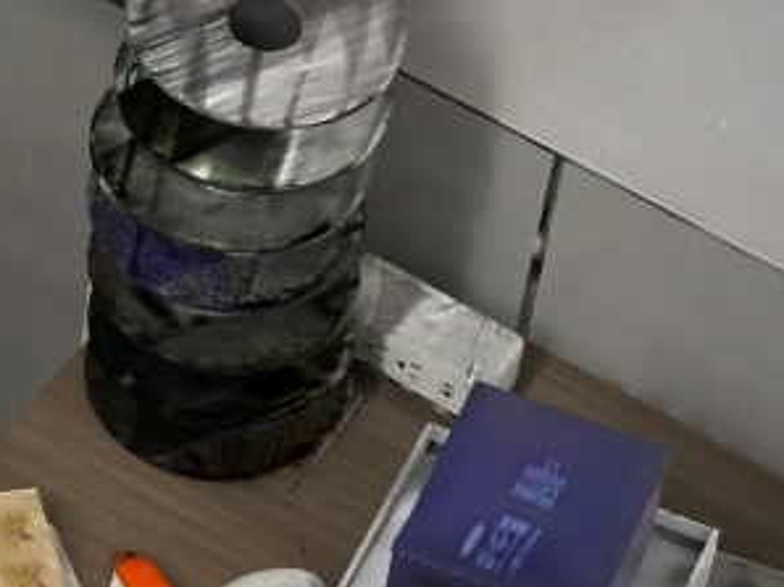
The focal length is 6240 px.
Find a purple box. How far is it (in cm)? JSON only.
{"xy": [569, 551], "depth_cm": 435.5}
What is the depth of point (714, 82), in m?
4.526
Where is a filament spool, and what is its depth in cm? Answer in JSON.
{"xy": [109, 282], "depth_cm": 462.0}
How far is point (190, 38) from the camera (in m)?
4.411
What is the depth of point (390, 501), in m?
4.507
